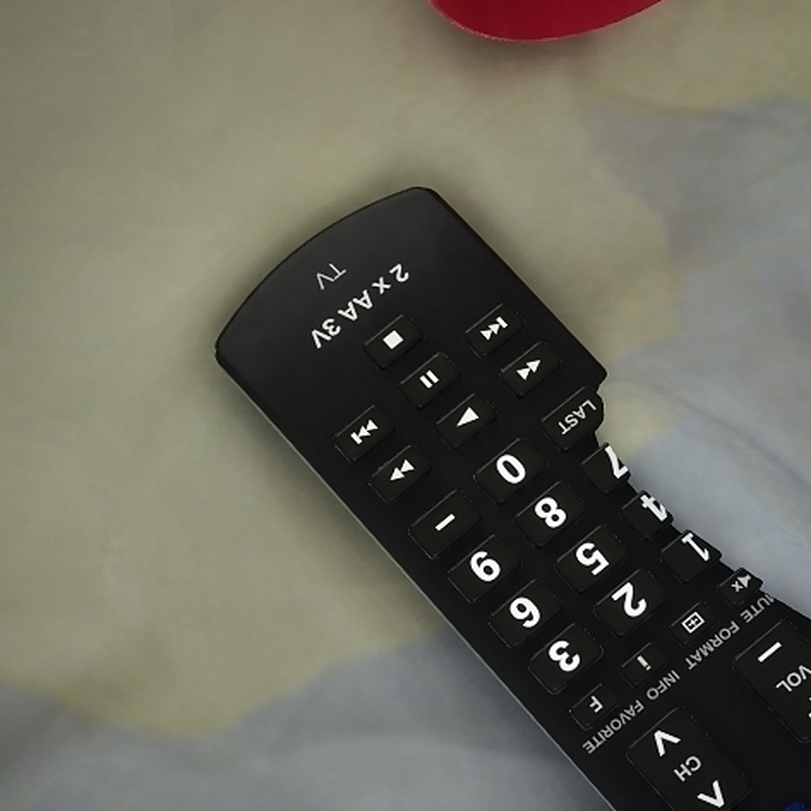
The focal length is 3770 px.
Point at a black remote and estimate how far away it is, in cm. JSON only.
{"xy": [743, 684], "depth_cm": 62.4}
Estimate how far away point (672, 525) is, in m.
0.635
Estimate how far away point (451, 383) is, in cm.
64.7
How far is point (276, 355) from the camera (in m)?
0.655
